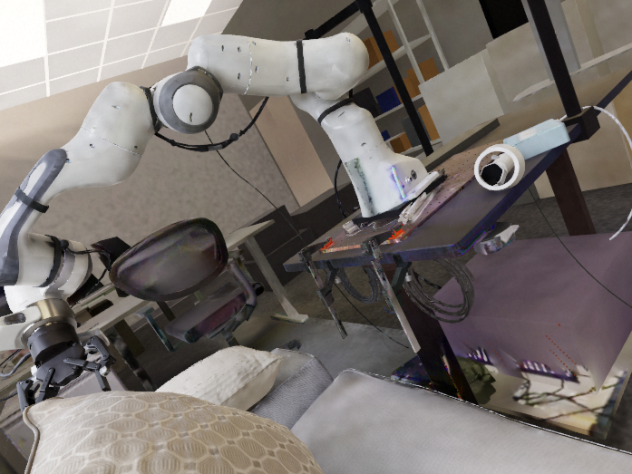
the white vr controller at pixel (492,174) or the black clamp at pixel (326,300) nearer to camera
The white vr controller
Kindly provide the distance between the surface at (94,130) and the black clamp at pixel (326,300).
Around 0.612 metres
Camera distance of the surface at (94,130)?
Around 0.704 metres
